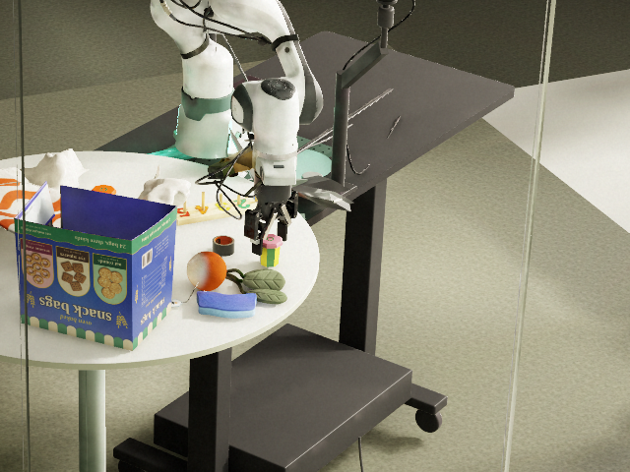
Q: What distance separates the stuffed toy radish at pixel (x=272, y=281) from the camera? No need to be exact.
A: 4.3 meters
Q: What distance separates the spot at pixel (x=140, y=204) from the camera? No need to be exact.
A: 4.2 meters
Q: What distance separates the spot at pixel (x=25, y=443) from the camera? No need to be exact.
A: 5.7 meters
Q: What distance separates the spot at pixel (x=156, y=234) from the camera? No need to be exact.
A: 4.1 meters
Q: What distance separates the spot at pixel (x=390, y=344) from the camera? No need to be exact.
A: 6.3 meters
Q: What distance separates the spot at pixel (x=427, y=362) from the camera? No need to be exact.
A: 6.2 meters
